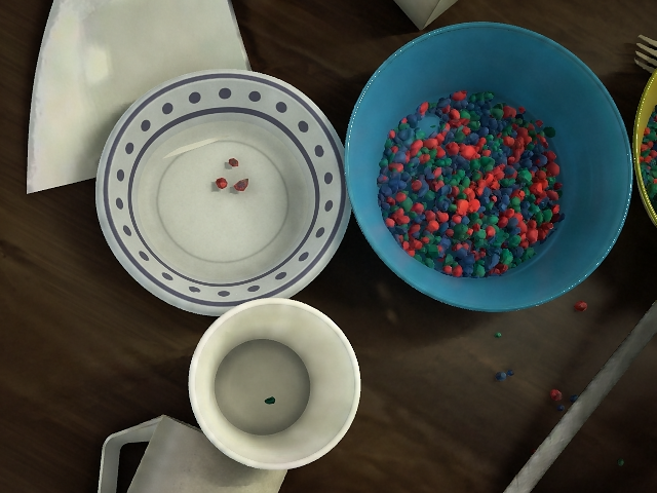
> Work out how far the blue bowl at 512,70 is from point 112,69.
Estimated: 25 cm.
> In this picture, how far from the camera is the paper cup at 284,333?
It's 64 cm away.
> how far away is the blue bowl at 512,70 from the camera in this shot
I'd say 68 cm.
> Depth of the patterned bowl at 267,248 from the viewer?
Somewhere near 68 cm.
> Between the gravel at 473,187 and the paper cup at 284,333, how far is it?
About 16 cm.
